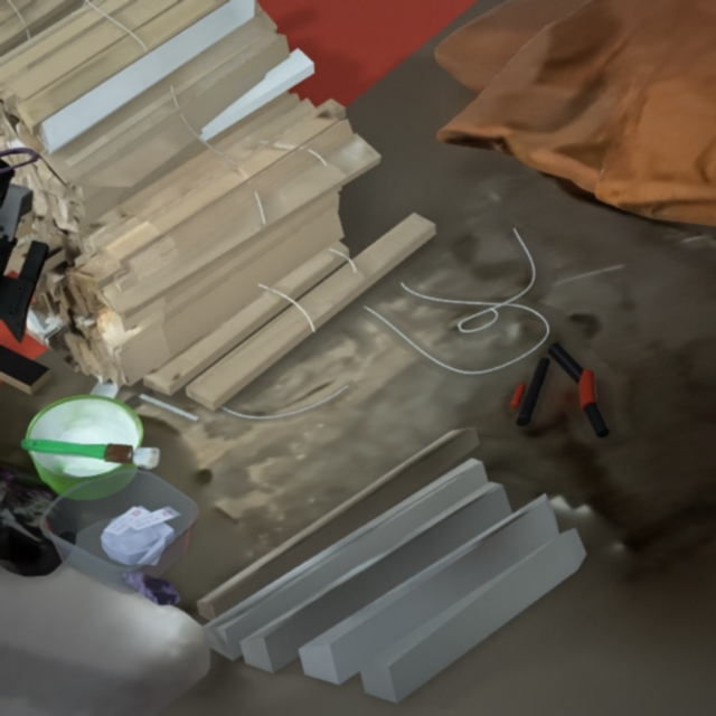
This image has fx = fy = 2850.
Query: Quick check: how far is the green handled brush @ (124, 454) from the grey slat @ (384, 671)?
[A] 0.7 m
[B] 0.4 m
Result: [B]
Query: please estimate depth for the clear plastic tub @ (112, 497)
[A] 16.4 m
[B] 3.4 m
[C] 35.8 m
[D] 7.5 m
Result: [B]
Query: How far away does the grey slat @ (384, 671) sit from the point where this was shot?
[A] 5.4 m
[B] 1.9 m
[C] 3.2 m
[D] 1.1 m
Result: [C]
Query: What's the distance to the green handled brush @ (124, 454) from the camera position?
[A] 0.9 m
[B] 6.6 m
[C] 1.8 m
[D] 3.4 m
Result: [D]
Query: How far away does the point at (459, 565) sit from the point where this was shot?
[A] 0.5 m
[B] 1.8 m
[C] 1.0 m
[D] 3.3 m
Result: [D]
